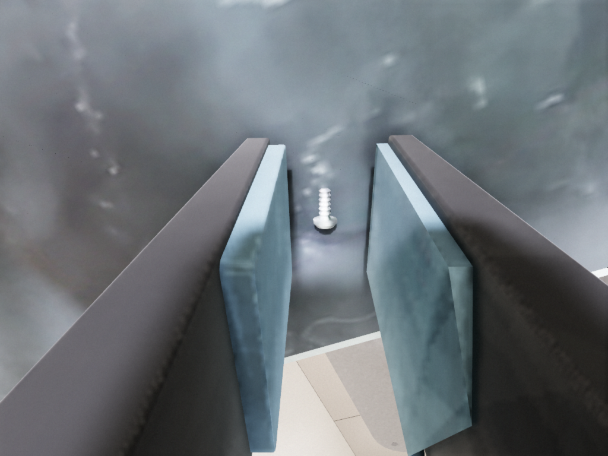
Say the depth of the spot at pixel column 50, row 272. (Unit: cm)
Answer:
8.8 centimetres.
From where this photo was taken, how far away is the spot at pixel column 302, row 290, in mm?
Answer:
About 88 millimetres from the camera.
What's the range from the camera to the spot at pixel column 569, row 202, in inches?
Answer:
About 2.9 inches.
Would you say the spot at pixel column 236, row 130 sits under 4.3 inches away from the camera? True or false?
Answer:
True
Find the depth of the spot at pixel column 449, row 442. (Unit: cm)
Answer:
Maybe 3.5 centimetres.
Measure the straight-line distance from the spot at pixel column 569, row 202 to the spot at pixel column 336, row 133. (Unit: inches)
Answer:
I'd say 2.1 inches.
